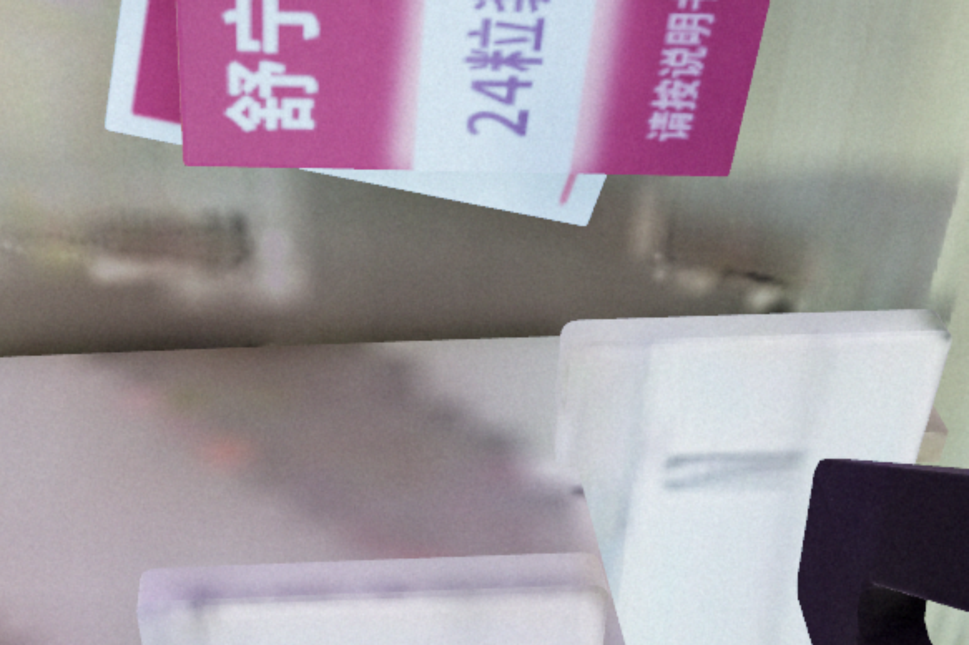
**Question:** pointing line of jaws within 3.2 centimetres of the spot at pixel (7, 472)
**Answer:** No.

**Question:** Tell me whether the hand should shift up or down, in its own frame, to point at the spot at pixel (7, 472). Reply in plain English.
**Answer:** Go down.

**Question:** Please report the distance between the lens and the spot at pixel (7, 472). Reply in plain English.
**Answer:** Roughly 25.8 centimetres.

